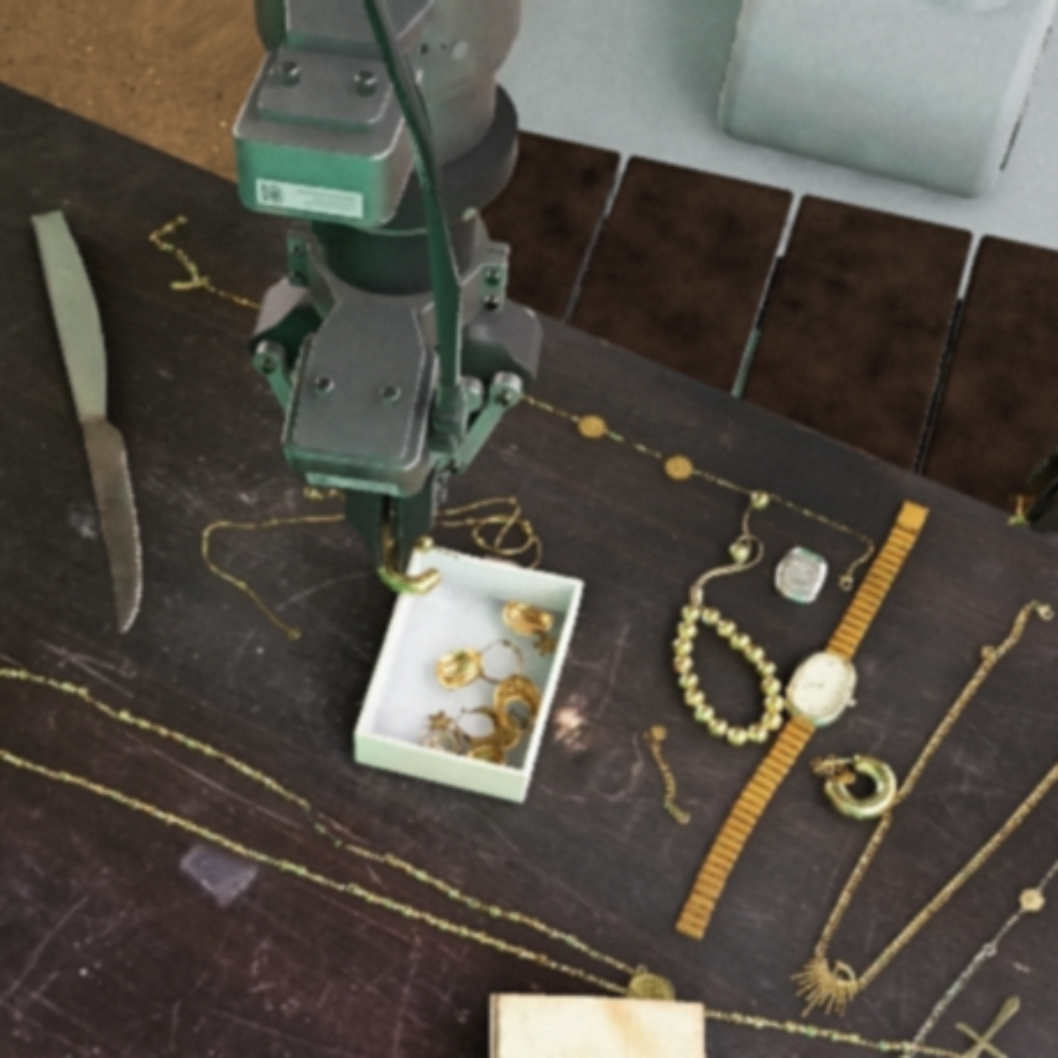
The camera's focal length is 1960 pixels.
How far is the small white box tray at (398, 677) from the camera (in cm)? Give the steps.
True size ≈ 9.0 cm
Edge pixels: (434, 780), (498, 557)
Size in pixels = √((498 − 434)² + (780 − 557)²) = 232 px
Depth = focal length × true size ÷ size in pixels = 1960 × 9.0 ÷ 232 = 76.0 cm
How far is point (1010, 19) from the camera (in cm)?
128.9
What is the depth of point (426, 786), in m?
0.728
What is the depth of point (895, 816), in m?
0.712
